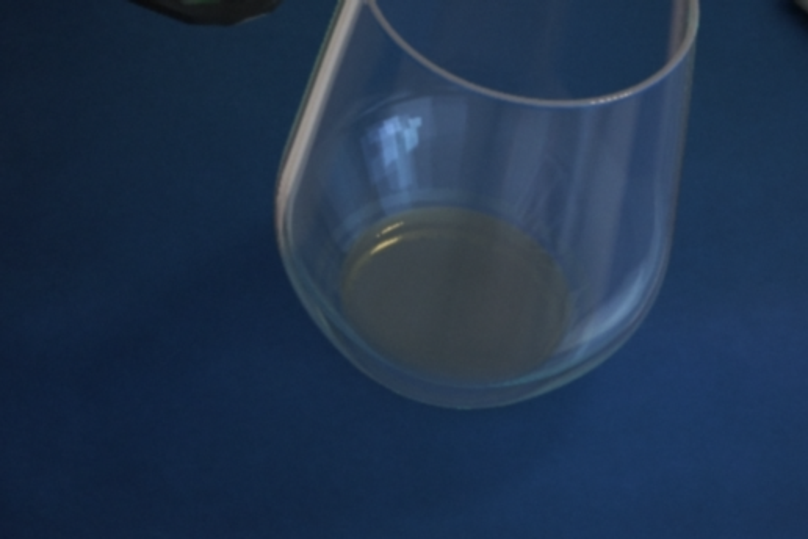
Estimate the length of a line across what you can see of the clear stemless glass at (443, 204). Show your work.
True size ≈ 8.7 cm
Opposite edges: (274, 204), (678, 204)
Size in the image = 678 - 274 = 404 px
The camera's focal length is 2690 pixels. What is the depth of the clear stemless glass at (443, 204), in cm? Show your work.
Depth = focal length · true size / size in the image = 2690 · 8.7 / 404 = 57.9 cm
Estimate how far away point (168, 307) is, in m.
0.61
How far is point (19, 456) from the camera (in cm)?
57.7
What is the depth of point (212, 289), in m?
0.61
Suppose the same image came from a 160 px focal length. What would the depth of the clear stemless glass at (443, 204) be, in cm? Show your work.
Depth = focal length · true size / size in the image = 160 · 8.7 / 404 = 3.4 cm
